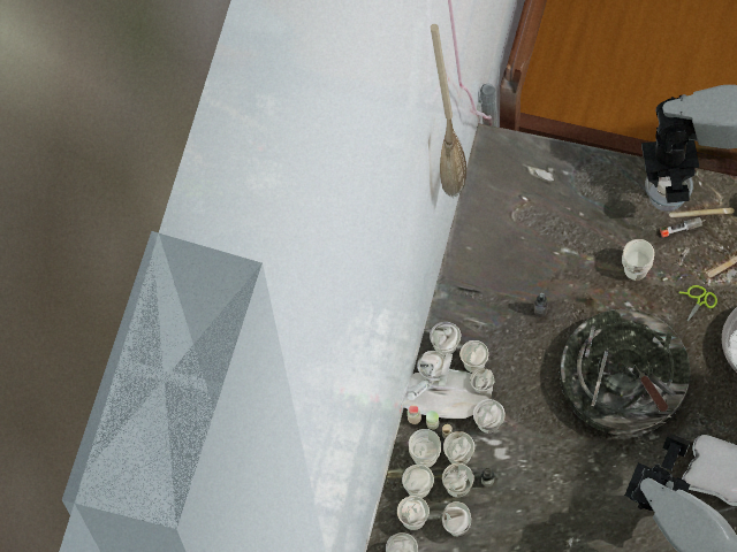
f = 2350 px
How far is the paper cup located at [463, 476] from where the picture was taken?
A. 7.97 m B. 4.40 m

B. 4.40 m

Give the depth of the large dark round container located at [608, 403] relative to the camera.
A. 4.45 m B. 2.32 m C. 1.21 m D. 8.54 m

A. 4.45 m

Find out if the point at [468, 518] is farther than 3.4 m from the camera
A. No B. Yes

B. Yes

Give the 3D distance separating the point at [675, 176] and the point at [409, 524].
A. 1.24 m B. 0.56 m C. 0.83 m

C. 0.83 m

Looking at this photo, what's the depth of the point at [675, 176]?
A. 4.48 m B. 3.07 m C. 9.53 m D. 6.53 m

A. 4.48 m

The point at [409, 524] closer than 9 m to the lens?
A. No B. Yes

B. Yes

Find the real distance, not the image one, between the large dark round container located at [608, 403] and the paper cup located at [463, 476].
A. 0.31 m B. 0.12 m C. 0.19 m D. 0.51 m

A. 0.31 m

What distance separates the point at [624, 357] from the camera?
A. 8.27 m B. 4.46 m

B. 4.46 m

